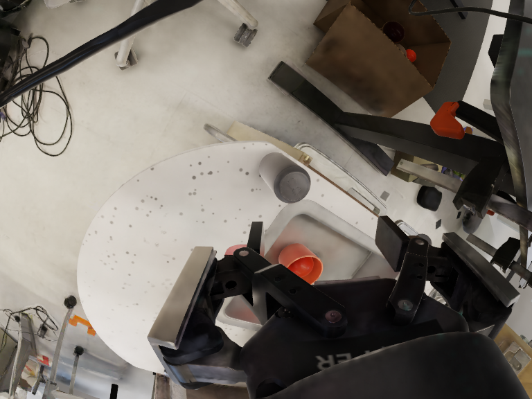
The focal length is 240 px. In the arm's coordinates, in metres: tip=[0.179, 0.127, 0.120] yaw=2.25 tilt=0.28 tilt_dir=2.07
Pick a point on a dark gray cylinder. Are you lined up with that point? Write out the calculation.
Dark gray cylinder: at (285, 175)
Going straight down, the gripper lands at: (289, 189)
Offset right in the image ≈ -0.021 m
Offset up in the image ≈ 0.033 m
Image right, in the arm's axes = (cos(yaw), sin(yaw)) = (cos(2.25), sin(2.25)) = (-0.628, 0.778)
Image up, in the arm's axes = (-sin(yaw), cos(yaw)) = (-0.778, -0.628)
Move = offset right × image right + offset up × image up = -0.021 × (-0.628, 0.778) + 0.033 × (-0.778, -0.628) = (-0.012, -0.037) m
Goal = tip + move = (0.179, 0.127) + (-0.012, -0.037) = (0.167, 0.090) m
Distance to move = √((-0.012)² + (-0.037)²) = 0.039 m
Lined up (within 0.02 m)? 0.039 ≥ 0.02, so no
